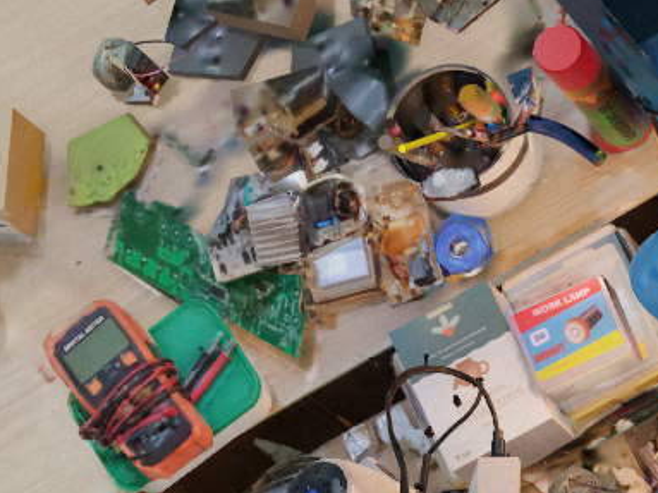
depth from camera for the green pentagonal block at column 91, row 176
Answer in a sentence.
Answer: It's 15.1 feet away.
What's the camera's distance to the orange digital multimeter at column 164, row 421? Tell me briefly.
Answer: Depth: 14.5 feet.
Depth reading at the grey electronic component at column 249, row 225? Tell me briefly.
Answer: 14.7 feet or so.
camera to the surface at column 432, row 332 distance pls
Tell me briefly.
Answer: 14.3 feet from the camera.
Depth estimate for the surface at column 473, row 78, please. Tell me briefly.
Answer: 14.5 feet.
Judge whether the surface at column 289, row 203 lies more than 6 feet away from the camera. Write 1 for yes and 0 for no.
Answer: 1
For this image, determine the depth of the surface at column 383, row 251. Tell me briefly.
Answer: 14.7 feet from the camera.
